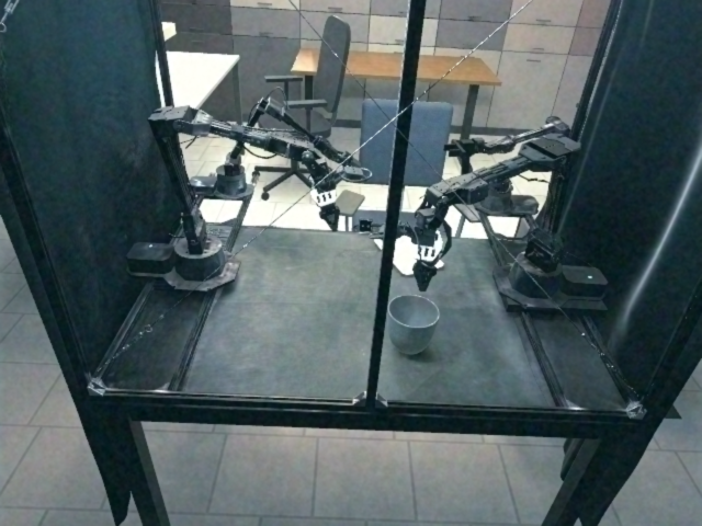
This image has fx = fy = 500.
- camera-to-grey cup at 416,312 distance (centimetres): 127
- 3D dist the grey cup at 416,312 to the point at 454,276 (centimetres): 30
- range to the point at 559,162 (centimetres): 111
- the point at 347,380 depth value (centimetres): 115
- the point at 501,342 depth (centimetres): 128
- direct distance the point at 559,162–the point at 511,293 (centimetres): 41
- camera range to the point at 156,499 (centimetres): 132
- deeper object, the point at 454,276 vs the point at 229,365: point at 454,276
